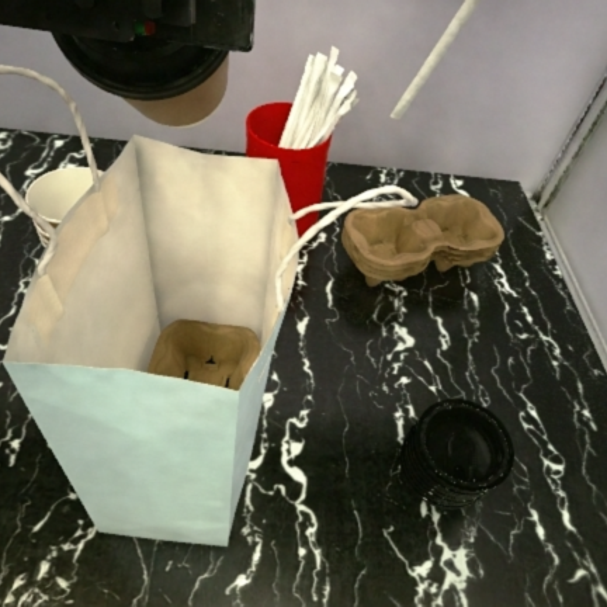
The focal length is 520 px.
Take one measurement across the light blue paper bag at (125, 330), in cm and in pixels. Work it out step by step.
Physical size ≈ 25.9 cm
Endpoints: (75, 490), (183, 147)
Apparent size = √((183 − 75)² + (490 − 147)²) = 360 px
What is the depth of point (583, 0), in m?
0.683
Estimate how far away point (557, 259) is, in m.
0.800
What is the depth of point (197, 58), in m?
0.250
